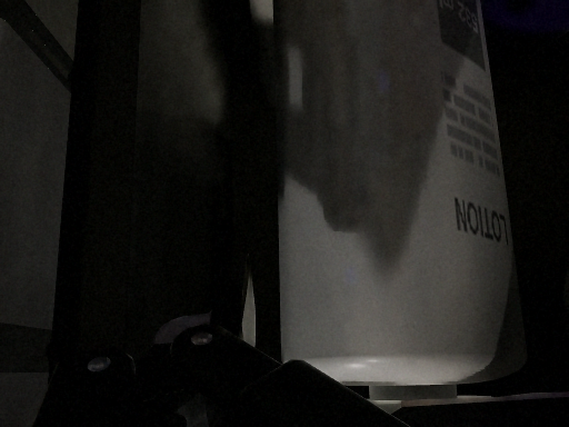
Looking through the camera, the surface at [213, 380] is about 10 cm away.
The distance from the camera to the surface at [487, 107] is 19 cm.
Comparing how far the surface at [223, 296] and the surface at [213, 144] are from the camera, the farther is the surface at [213, 144].
